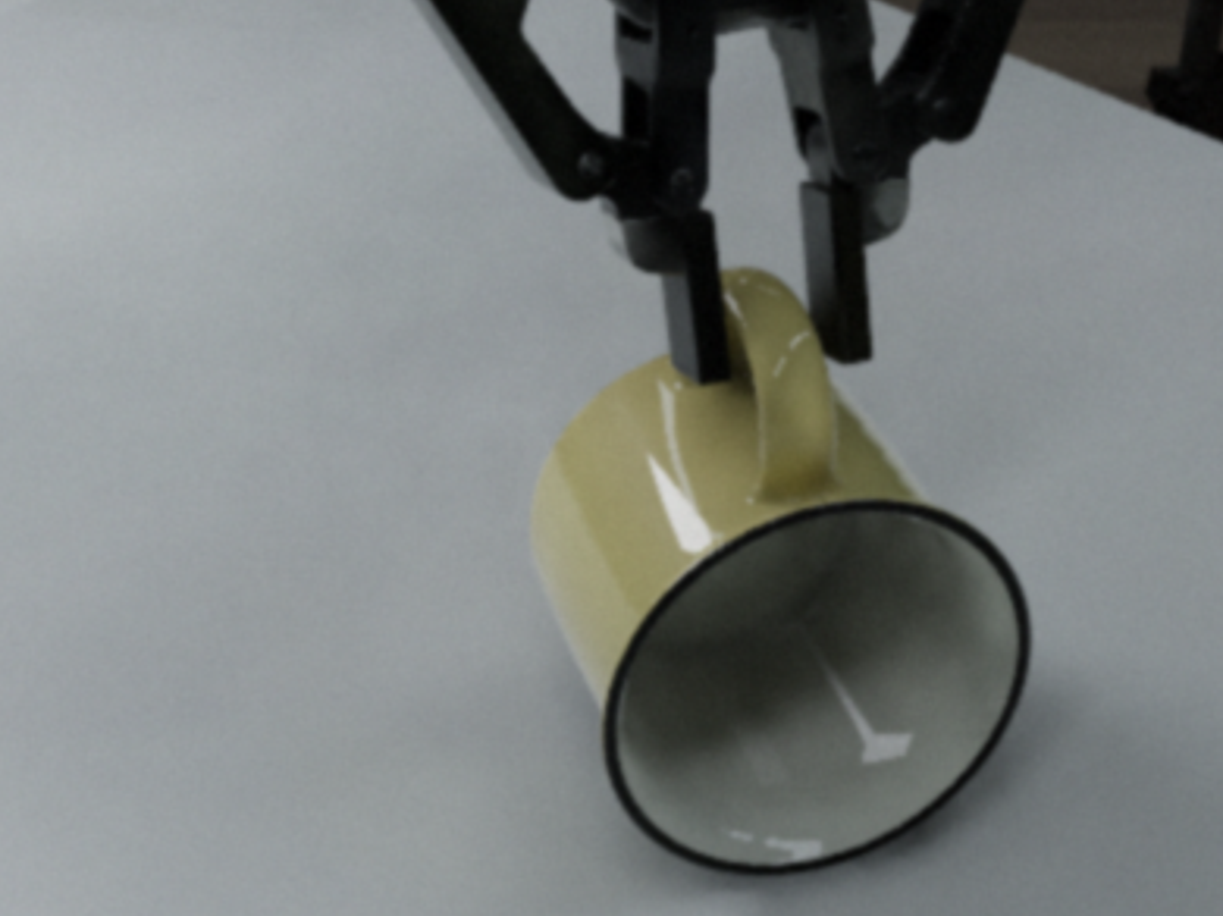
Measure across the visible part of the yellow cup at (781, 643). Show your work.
Real span: about 12.0 cm
Endpoints: (588, 401), (924, 821)
Span in pixels = sqrt((924 - 588)^2 + (821 - 401)^2) = 538 px
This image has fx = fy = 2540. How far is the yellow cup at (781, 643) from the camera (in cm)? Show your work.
Distance from the camera = focal length * real span / span in pixels = 2540 * 12.0 / 538 = 56.7 cm
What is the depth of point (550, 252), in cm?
78.1
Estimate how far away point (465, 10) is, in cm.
49.0
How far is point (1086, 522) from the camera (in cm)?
66.6
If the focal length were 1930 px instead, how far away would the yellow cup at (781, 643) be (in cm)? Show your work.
Distance from the camera = focal length * real span / span in pixels = 1930 * 12.0 / 538 = 43.0 cm
